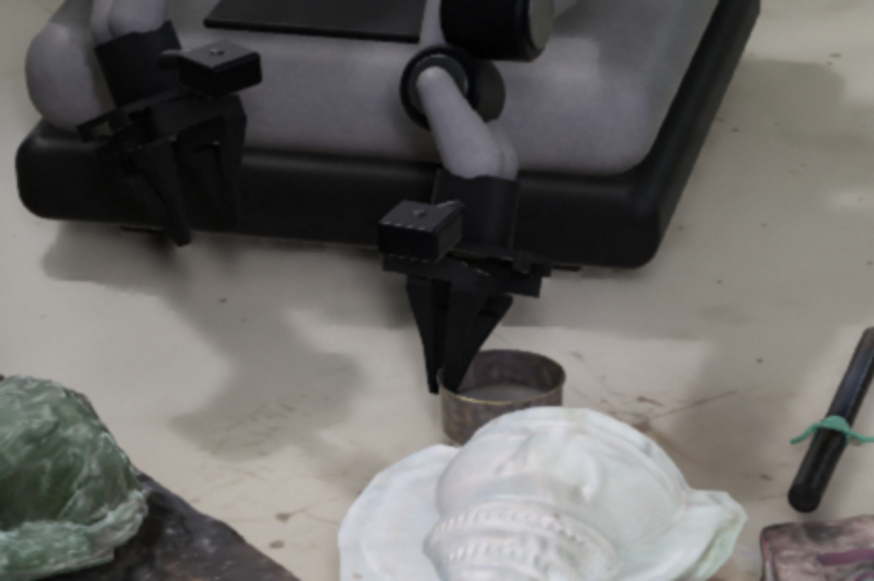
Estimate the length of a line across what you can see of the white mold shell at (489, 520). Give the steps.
Actual span ≈ 24.1 cm
Edges: (346, 517), (742, 528)
Span in the image = sqrt((742 - 346)^2 + (528 - 517)^2) = 396 px
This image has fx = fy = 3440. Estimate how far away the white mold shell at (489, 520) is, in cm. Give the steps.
Distance from the camera = focal length * actual span / span in the image = 3440 * 24.1 / 396 = 209.4 cm
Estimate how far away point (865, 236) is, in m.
2.619
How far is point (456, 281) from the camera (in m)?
2.229
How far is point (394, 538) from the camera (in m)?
2.063
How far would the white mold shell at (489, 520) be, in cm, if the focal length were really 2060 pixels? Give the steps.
Distance from the camera = focal length * actual span / span in the image = 2060 * 24.1 / 396 = 125.4 cm
